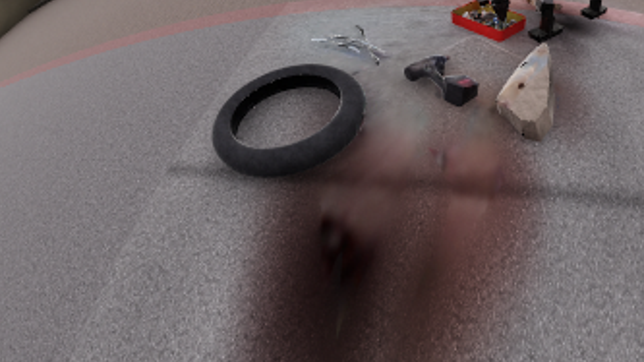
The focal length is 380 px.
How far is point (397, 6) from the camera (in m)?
1.717
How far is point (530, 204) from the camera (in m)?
0.886
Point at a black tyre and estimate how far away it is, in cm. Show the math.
Pixel: (351, 113)
Opposite edges: (217, 156), (360, 85)
Size in the image = sqrt((360 - 217)**2 + (156 - 85)**2) = 160 px
Actual size ~ 50.7 cm
Depth = focal length * actual size / size in the image = 380 * 50.7 / 160 = 120.4 cm
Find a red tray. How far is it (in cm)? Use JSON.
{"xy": [478, 30], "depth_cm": 140.6}
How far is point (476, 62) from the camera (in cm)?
129.8
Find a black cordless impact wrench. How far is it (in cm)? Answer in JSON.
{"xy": [453, 88], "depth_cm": 112.6}
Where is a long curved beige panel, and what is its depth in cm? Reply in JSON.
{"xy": [515, 99], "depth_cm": 103.7}
